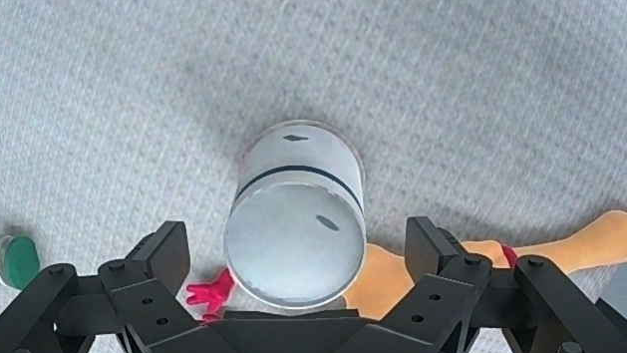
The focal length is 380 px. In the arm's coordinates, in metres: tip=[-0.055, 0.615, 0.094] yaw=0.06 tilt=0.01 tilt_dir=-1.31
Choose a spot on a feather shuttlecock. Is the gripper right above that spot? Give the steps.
Feather shuttlecock: pixel (3, 262)
Spot straight below the gripper: (297, 185)
Gap right in the picture ≈ -0.205 m
Gap up in the picture ≈ -0.049 m
Picture right, in the arm's axes = (cos(yaw), sin(yaw)) = (cos(0.06), sin(0.06)) = (0.998, 0.060)
Picture up, in the arm's axes = (-sin(yaw), cos(yaw)) = (-0.060, 0.998)
Move = gap right × picture right + gap up × picture up = -0.205 × (0.998, 0.060) + (-0.049) × (-0.060, 0.998) = (-0.202, -0.061) m
New position = tip + move = (-0.055, 0.615) + (-0.202, -0.061) = (-0.257, 0.554) m
Length of the move = √((-0.202)² + (-0.061)²) = 0.211 m
Lined up (within 0.02 m)? 0.211 ≥ 0.02, so no
